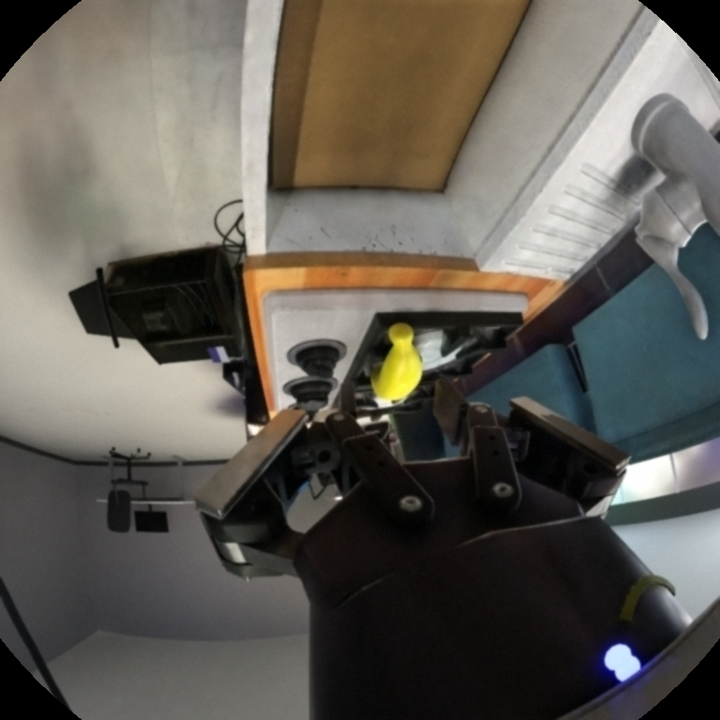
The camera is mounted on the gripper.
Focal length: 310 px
What's the depth to the spot at column 364, row 523? Answer in cm. Reply in plain English.
7.2 cm.
What's the depth to the tap lever seen at column 662, row 246? Answer in cm. Reply in plain English.
10.2 cm.
What's the depth to the stove knob seen at column 306, row 391? Answer in cm. Reply in plain English.
30.8 cm.
What's the depth to the spot at column 211, row 316? Answer in cm. Reply in plain English.
103.0 cm.
What's the depth to the spot at column 165, row 376? Answer in cm. Reply in plain English.
154.2 cm.
What's the depth to the spot at column 350, row 114? Answer in cm. Reply in plain English.
16.2 cm.
Measure the stove knob seen at column 306, row 391 to the tap lever seen at column 662, row 246, straight line. Answer in cm. Reply in plain English.
roughly 30.9 cm
